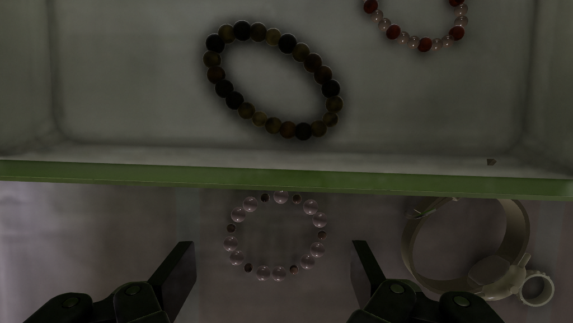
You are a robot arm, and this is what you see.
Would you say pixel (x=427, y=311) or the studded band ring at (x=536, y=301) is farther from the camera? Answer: The studded band ring at (x=536, y=301).
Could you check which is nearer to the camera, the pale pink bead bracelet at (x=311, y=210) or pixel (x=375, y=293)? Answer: Pixel (x=375, y=293).
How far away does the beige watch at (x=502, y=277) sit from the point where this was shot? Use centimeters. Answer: 15 centimeters.
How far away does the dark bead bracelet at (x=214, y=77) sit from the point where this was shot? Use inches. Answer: 6 inches.
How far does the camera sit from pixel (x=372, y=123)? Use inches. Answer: 7 inches.
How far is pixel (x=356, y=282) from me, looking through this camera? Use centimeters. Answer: 14 centimeters.
